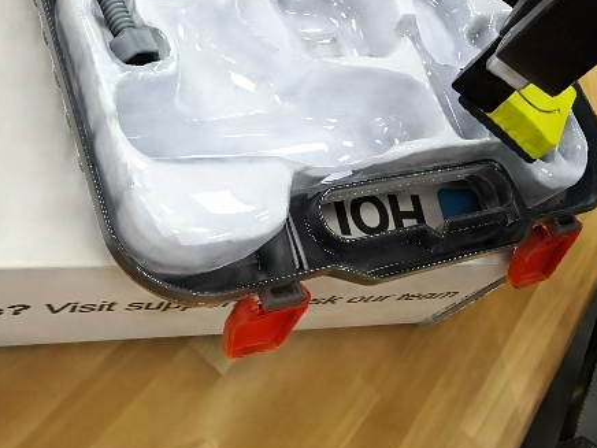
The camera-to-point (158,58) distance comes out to 299 millimeters.
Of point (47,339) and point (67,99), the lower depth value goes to point (67,99).
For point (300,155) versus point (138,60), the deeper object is point (300,155).
